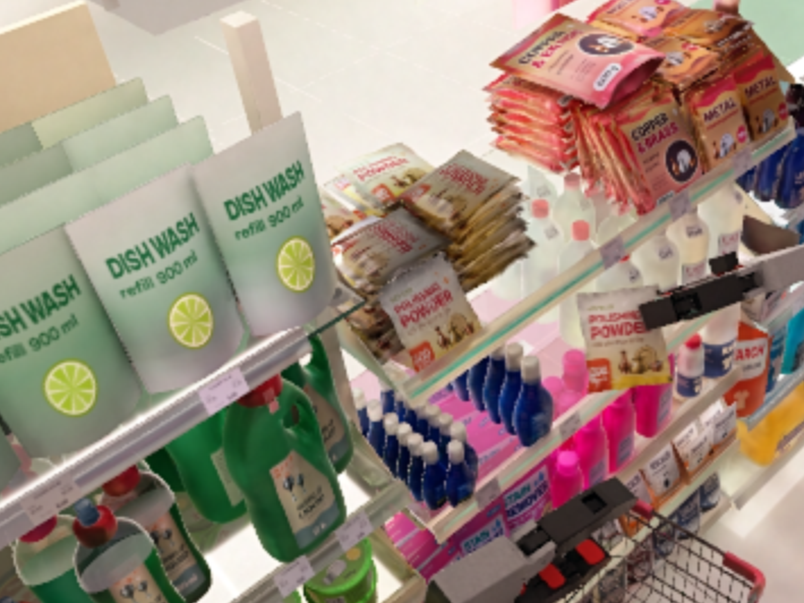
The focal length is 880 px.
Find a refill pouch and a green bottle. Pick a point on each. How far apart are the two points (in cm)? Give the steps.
Refill pouch: pixel (177, 300), depth ≈ 89.8 cm
Green bottle: pixel (112, 561), depth ≈ 96.9 cm
Difference in the image plane ≈ 30.4 cm
Depth difference = 96.9 - 89.8 = 7.1 cm
Straight-line distance = sqrt(difference in the image plane^2 + depth difference^2) = sqrt(30.4^2 + 7.1^2) = 31.2 cm
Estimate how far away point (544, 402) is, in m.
1.440
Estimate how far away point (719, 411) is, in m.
2.104
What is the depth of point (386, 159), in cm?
142.1
